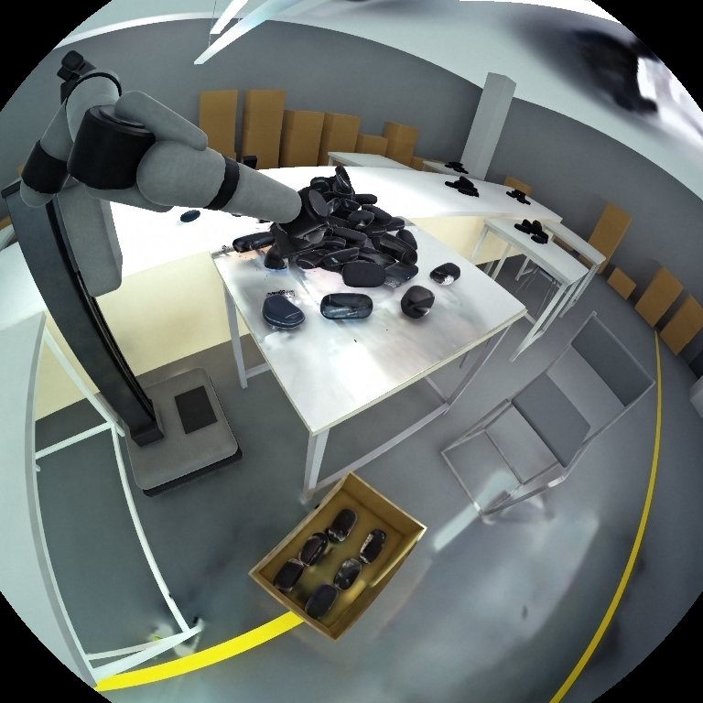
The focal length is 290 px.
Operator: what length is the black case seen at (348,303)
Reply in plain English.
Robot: The maximum extent of the black case seen at (348,303) is roughly 13.8 cm.
